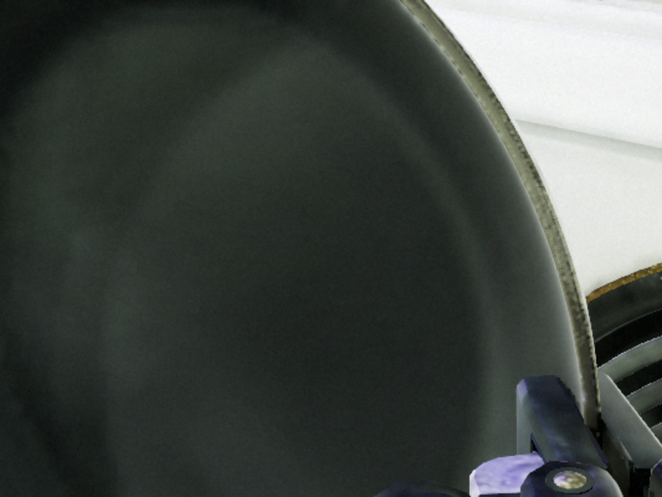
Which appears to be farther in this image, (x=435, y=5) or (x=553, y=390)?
(x=435, y=5)

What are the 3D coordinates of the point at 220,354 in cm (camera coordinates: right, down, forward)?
(-2.6, 2.5, 21.5)

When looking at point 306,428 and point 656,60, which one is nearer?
point 306,428

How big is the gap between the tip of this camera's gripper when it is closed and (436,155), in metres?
0.054

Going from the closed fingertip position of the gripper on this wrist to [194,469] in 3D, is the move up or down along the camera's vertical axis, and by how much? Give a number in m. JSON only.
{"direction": "down", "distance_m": 0.023}

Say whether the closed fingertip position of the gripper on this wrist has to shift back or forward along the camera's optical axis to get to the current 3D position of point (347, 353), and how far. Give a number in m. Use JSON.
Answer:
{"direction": "forward", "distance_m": 0.032}

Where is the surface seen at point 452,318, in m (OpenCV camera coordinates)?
(0.024, 0.014, 0.184)

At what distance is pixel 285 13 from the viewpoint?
0.184m

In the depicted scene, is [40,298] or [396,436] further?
[40,298]

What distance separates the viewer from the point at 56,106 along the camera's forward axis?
22.3 cm

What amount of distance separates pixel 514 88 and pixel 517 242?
179mm

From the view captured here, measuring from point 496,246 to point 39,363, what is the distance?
0.136 metres

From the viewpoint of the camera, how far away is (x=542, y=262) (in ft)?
0.507

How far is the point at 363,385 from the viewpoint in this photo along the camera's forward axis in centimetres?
19.8

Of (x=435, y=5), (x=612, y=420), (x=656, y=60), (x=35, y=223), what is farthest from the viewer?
(x=435, y=5)

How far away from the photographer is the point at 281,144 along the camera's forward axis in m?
0.194

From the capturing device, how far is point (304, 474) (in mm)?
211

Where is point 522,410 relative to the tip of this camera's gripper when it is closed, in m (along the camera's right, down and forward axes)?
(-0.008, -0.004, -0.009)

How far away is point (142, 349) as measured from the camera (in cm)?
22.7

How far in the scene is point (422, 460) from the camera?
0.639 feet

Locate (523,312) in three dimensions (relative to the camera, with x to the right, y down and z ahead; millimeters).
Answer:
(35, 12, 170)

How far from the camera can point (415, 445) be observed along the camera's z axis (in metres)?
0.195

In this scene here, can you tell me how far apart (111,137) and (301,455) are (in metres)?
0.086

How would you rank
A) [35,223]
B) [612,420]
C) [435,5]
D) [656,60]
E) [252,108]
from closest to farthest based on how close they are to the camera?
[612,420] < [252,108] < [35,223] < [656,60] < [435,5]

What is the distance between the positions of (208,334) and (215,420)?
0.071ft
